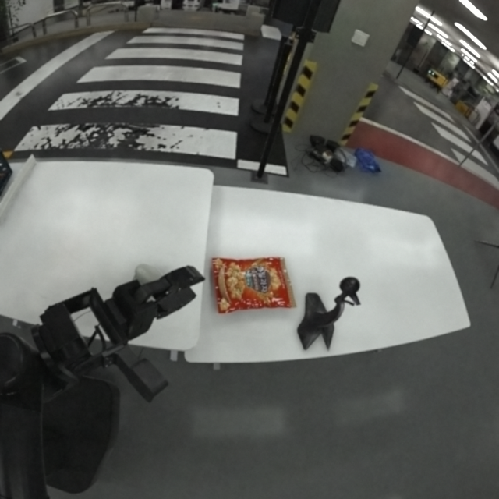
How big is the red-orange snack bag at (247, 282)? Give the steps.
Real size: about 21.3 cm
Endpoints: (214, 286), (289, 279)
Size in pixels = sqrt((289 - 214)^2 + (286 - 279)^2) = 75 px
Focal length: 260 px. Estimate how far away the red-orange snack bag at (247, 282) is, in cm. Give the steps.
Distance from the camera = focal length * real size / size in pixels = 260 * 21.3 / 75 = 73.8 cm
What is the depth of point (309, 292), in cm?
74.5
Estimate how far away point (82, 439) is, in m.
0.686
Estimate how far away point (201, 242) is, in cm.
71.3
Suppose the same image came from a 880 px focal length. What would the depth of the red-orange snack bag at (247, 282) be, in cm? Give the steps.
Distance from the camera = focal length * real size / size in pixels = 880 * 21.3 / 75 = 249.9 cm
